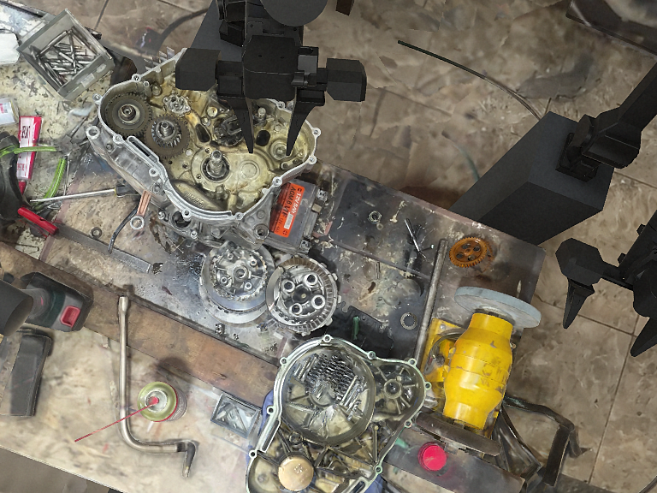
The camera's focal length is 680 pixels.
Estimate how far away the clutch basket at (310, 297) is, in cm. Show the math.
Actual span ≈ 11.3 cm
Edge pixels: (267, 282), (336, 308)
Span in pixels = √((336 − 267)² + (308 − 282)²) = 74 px
Distance from the camera = focal length × actual span / span in pixels = 680 × 11.3 / 74 = 103.8 cm
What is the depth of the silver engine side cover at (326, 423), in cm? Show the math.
Actual span ≈ 18.5 cm
Edge pixels: (268, 404), (392, 446)
Span in pixels = √((392 − 268)² + (446 − 404)²) = 131 px
Distance from the camera = focal length × actual span / span in pixels = 680 × 18.5 / 131 = 96.0 cm
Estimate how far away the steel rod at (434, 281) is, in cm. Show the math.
Actual span ≈ 18.1 cm
Edge pixels: (418, 348), (445, 241)
Span in pixels = √((445 − 418)² + (348 − 241)²) = 110 px
Distance from the camera = focal length × actual span / span in pixels = 680 × 18.1 / 110 = 111.9 cm
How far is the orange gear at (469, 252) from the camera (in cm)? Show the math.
Actual span ≈ 6.1 cm
Edge pixels: (449, 252), (486, 252)
Span in pixels = 486 − 449 = 37 px
Distance from the camera = focal length × actual span / span in pixels = 680 × 6.1 / 37 = 112.1 cm
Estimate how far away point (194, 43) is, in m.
1.165
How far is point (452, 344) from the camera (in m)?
1.037
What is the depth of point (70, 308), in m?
0.961
